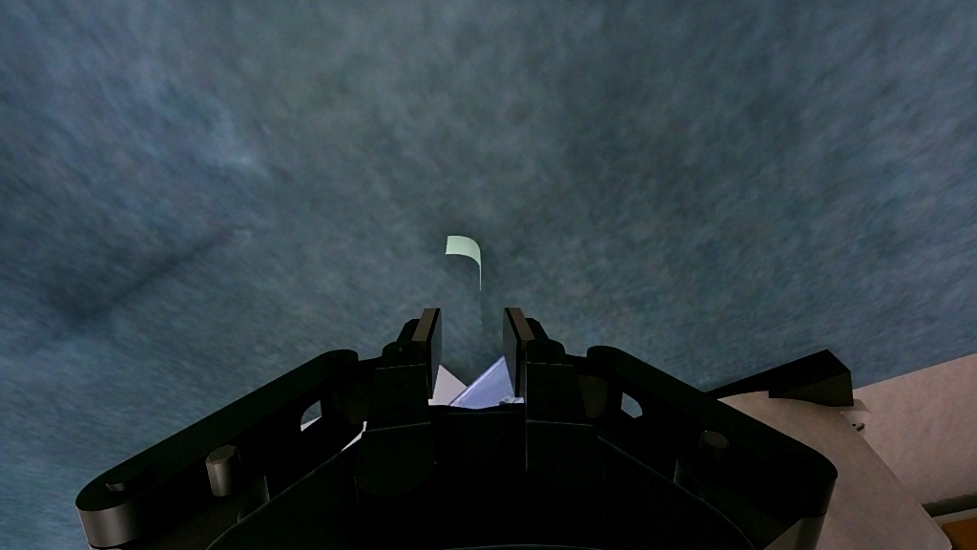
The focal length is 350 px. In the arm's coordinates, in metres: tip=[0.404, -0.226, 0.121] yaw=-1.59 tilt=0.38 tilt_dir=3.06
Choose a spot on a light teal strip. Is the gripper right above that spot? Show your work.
Light teal strip: at (465, 243)
Going straight down, the gripper lands at: (473, 268)
Offset right in the image ≈ -0.004 m
Offset up in the image ≈ 0.019 m
Image right, in the arm's axes = (cos(yaw), sin(yaw)) = (cos(-1.59), sin(-1.59)) = (-0.019, -1.000)
Image up, in the arm's axes = (-sin(yaw), cos(yaw)) = (1.000, -0.019)
Move = offset right × image right + offset up × image up = -0.004 × (-0.019, -1.000) + 0.019 × (1.000, -0.019) = (0.019, 0.004) m
New position = tip + move = (0.404, -0.226) + (0.019, 0.004) = (0.423, -0.222) m
Distance to move = √(0.019² + 0.004²) = 0.019 m
Lined up (within 0.02 m)? 0.019 < 0.02, so yes
